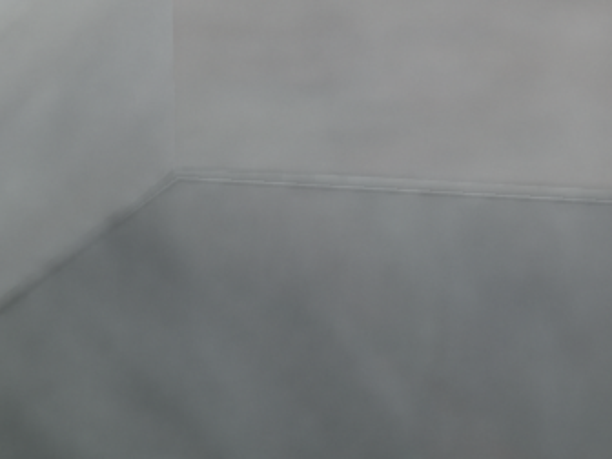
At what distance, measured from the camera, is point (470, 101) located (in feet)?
0.252

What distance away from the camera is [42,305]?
80 millimetres

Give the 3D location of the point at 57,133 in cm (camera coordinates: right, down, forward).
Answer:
(-1.3, -0.5, 8.3)

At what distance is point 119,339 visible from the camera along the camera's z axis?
0.078m

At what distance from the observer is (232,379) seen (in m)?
0.075

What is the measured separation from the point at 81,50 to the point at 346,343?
2.3 cm

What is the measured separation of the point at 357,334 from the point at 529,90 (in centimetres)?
1.5

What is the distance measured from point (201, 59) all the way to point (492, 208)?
0.016 meters

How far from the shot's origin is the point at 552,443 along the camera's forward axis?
0.074m

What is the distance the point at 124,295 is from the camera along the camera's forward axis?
0.077 meters

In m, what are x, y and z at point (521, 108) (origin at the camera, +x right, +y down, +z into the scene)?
(0.011, -0.006, 0.077)

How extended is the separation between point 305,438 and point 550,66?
0.022m

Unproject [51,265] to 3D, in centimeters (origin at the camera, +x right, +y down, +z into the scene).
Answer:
(-1.3, 0.2, 7.9)

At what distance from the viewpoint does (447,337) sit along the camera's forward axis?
7.4 cm

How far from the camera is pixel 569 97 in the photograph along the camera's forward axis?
0.077 metres

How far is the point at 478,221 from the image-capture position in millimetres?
74
